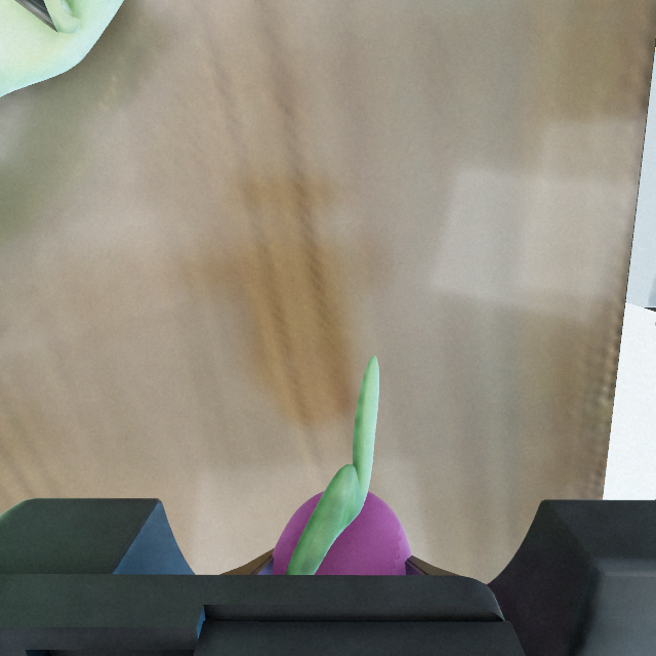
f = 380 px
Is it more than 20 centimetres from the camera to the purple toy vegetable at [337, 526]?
nope

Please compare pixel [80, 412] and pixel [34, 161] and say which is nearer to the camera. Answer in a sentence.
Pixel [34, 161] is in front.

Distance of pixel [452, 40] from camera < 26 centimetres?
yep

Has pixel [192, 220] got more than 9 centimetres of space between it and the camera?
yep

